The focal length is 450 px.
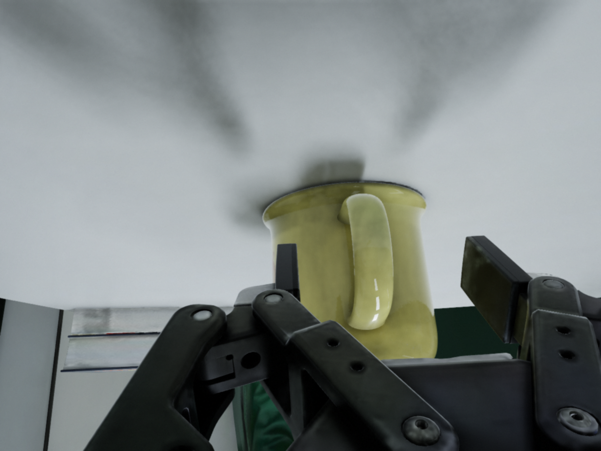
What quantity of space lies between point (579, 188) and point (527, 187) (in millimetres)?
32

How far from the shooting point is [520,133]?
0.187 metres

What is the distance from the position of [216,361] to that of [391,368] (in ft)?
0.147

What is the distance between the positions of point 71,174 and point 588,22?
0.201 metres

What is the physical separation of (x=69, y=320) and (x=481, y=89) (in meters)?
1.334

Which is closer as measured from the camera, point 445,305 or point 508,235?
point 508,235

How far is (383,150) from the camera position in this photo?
0.195 metres

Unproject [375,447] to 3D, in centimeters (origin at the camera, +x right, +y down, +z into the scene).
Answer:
(1.2, 3.6, 7.4)

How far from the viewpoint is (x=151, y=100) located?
150mm

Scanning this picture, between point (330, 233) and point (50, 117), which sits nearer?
point (50, 117)

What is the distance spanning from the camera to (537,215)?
29.6cm

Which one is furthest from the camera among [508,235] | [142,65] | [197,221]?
[508,235]

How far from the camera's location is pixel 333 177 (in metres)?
0.220

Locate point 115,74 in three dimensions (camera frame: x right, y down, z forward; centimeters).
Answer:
(-5.6, -4.6, 13.7)

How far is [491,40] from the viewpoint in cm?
13.1

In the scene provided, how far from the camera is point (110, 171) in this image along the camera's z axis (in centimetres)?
20.0

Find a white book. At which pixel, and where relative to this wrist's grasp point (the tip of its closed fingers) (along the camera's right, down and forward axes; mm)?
(147, 315), offset (-230, 106, 417)

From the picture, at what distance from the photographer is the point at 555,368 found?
8.4 centimetres
